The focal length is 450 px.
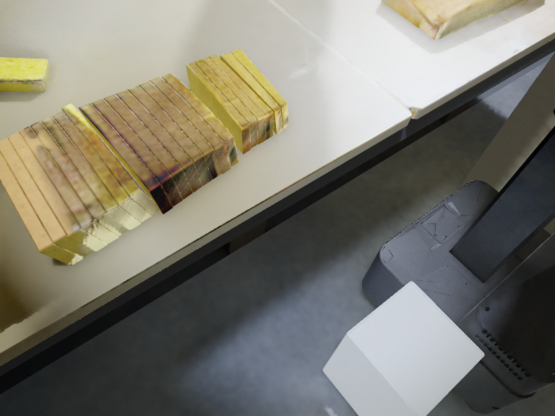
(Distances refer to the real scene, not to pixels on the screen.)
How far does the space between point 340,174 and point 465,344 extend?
747 millimetres

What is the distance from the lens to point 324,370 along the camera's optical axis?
1274 millimetres

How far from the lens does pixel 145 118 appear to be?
16.05 inches

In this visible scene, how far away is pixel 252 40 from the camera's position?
22.17 inches

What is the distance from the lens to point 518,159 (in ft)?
4.78

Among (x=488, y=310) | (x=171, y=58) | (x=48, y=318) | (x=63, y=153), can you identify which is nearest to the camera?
(x=48, y=318)

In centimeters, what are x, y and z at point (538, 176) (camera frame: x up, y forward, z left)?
(6.6, 95.7, -55.1)

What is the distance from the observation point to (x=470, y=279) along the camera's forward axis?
48.54 inches

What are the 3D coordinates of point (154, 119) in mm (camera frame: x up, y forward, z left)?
(80, 408, 111)

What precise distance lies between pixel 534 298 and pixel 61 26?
41.43 inches

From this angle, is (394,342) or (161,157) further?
(394,342)

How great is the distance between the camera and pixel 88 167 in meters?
0.37

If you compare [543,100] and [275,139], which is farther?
[543,100]

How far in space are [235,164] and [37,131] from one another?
0.575 feet

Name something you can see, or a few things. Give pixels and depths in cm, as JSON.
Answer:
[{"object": "white box", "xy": [383, 367], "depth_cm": 101.8}, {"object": "sliced block", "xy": [56, 160], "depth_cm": 37.2}, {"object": "cake slice", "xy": [148, 88], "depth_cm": 43.2}]

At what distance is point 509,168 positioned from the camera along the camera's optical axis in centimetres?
149.8

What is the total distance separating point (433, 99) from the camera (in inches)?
21.11

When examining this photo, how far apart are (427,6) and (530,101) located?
0.94 m
